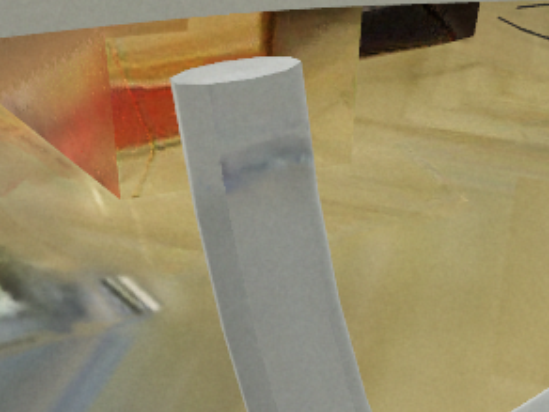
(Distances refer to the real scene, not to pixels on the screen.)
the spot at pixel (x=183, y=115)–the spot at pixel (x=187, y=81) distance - 0.010 m
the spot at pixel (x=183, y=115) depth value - 0.246 m
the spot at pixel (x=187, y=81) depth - 0.244 m
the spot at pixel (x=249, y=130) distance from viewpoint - 0.239 m
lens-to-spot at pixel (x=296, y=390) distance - 0.258 m
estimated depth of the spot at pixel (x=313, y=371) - 0.258 m
